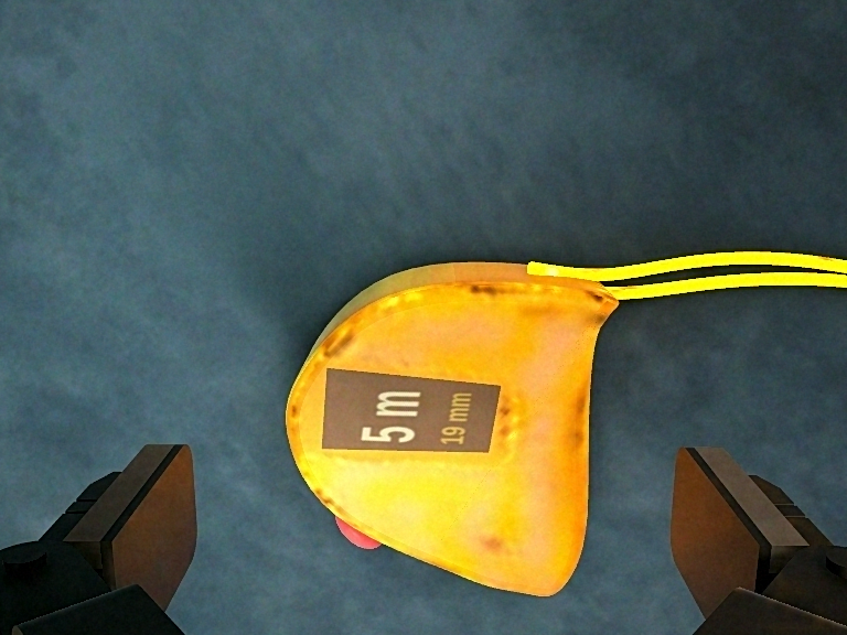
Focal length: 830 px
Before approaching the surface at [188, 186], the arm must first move 0.06 m left and 0.05 m up.
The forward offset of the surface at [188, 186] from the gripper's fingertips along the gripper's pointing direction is 0.06 m.
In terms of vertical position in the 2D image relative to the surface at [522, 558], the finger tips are further up.
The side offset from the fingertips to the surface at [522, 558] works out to 0.02 m right.
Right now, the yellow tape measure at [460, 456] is 0.03 m from the gripper tips.
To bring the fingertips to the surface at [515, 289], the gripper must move 0.02 m right, 0.03 m up and 0.03 m forward.
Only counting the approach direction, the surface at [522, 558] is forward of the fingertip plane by 0.03 m.
